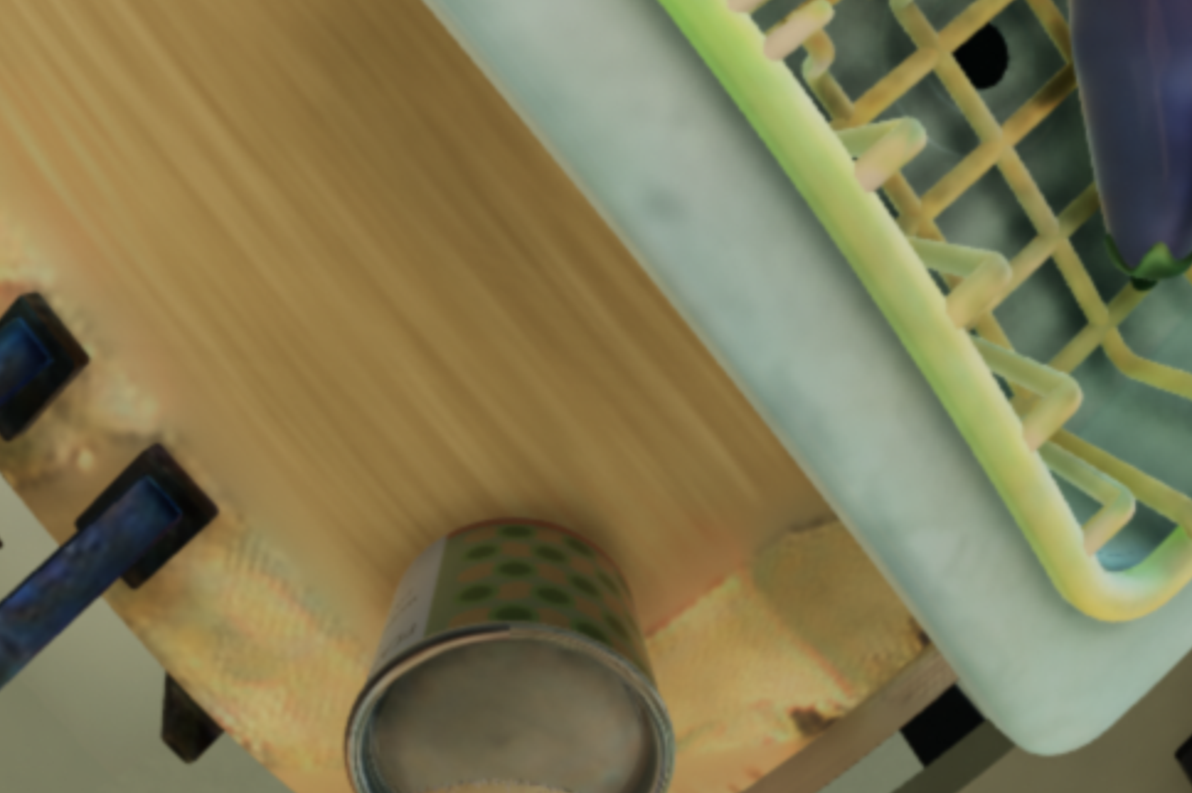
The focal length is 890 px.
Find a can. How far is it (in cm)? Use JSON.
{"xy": [506, 570], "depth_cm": 17.8}
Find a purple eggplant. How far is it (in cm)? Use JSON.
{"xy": [1166, 109], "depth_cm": 13.0}
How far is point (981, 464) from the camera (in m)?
0.124
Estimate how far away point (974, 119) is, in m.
0.165
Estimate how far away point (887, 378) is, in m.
0.125
